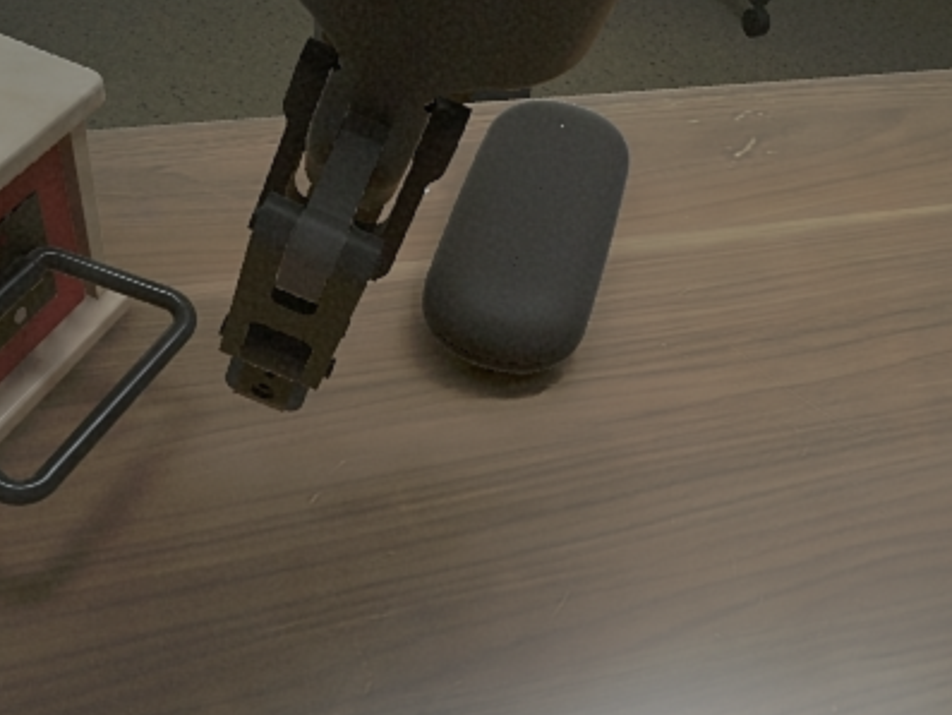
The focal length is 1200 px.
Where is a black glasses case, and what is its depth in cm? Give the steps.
Position in the image: (540, 245)
Edge pixels: (453, 210), (606, 261)
Size in pixels = sqrt((606 - 453)^2 + (261 - 210)^2) = 161 px
Physical size ≈ 6.8 cm
Distance from the camera = focal length * physical size / size in pixels = 1200 * 6.8 / 161 = 50.7 cm
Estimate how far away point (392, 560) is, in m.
0.425
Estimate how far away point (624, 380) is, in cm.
49.6
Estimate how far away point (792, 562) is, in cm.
44.5
